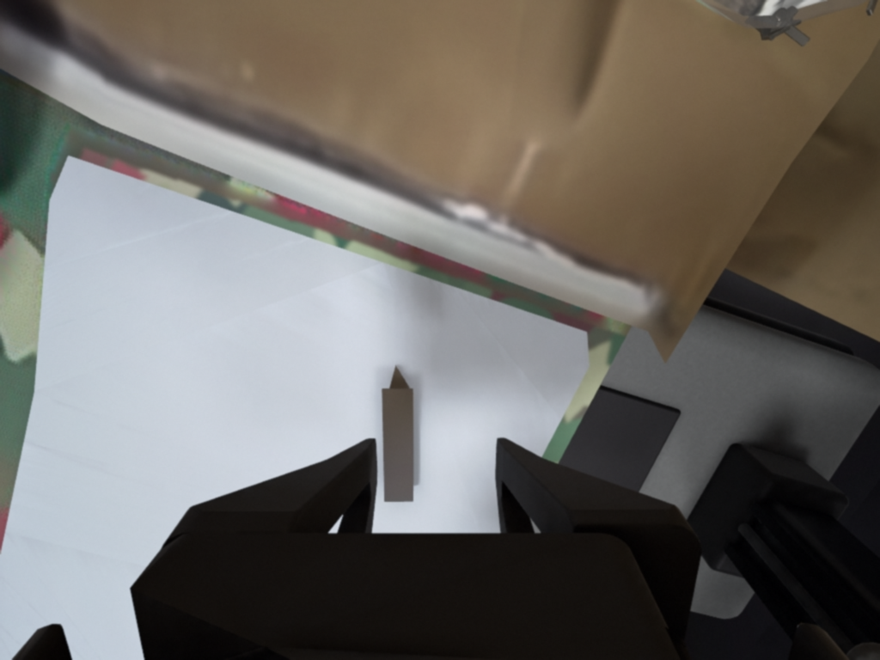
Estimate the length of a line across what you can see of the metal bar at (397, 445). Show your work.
True size ≈ 5.7 cm
Edge pixels: (397, 367), (397, 501)
Size in pixels = 501 − 367 = 134 px
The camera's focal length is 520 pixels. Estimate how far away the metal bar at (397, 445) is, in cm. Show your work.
Depth = focal length × true size / size in pixels = 520 × 5.7 / 134 = 22.1 cm
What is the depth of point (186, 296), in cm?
19.6
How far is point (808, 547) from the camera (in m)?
0.589
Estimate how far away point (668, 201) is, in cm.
18.7
